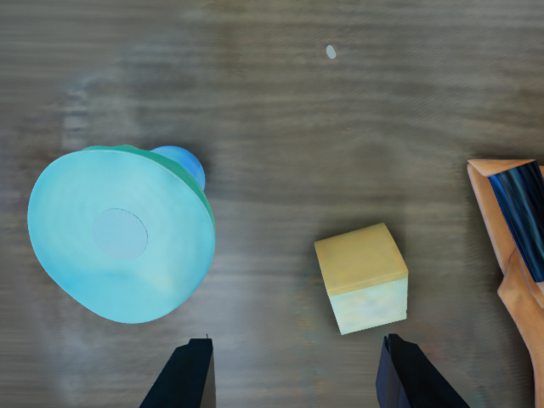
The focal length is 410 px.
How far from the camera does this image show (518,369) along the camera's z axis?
0.786 ft

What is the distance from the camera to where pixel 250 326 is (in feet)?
0.755

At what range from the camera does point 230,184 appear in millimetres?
204

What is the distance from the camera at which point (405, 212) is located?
209 mm

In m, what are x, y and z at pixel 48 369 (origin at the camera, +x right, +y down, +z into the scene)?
(-0.129, 0.095, 0.239)

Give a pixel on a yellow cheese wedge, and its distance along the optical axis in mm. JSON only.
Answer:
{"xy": [376, 300], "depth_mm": 200}

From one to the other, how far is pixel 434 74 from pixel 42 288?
0.740ft

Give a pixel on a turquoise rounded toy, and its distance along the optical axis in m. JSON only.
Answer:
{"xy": [106, 253], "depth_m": 0.133}

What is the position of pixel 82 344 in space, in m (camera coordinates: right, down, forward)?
(-0.107, 0.079, 0.233)

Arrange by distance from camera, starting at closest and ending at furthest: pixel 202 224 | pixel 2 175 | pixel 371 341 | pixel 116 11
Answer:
1. pixel 202 224
2. pixel 116 11
3. pixel 2 175
4. pixel 371 341

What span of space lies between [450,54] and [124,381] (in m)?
0.245

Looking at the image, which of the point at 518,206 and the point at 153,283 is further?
the point at 518,206

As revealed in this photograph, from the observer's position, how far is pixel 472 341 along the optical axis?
0.766 ft

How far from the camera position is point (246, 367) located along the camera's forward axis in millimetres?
239

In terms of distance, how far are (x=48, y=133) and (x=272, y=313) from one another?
0.145 meters

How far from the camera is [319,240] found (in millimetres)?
214

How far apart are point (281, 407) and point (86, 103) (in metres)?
0.200

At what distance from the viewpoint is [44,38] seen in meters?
0.183

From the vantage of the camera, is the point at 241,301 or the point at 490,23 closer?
the point at 490,23
